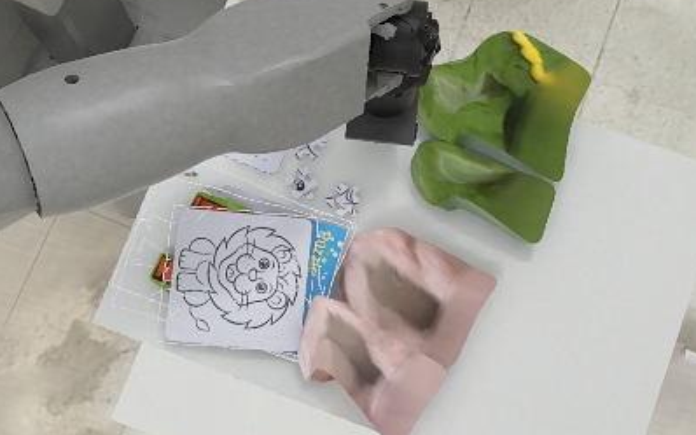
- camera to the puzzle at x=217, y=268 distance pls
Answer in a sentence.
- From where the picture was taken, the puzzle at x=217, y=268 is about 39 inches away.
- camera to the surface at x=100, y=100 distance pls
Answer in a sentence.
- From where the picture was taken, the surface at x=100, y=100 is about 27 inches away.
- camera to the surface at x=228, y=20 distance pls
Answer in a sentence.
- From where the picture was taken, the surface at x=228, y=20 is about 30 inches away.
- camera to the surface at x=91, y=112 distance pls
Answer in a sentence.
- From where the picture was taken, the surface at x=91, y=112 is about 27 inches away.
- camera to the surface at x=347, y=84 distance pls
Answer in a sentence.
- From where the picture was taken, the surface at x=347, y=84 is about 31 inches away.
- camera to the surface at x=324, y=327 distance pls
Answer in a sentence.
- From where the picture was taken, the surface at x=324, y=327 is about 37 inches away.
- From the camera, how far is the surface at x=411, y=318? Answer in a sentence.
- The surface at x=411, y=318 lies at roughly 38 inches from the camera.
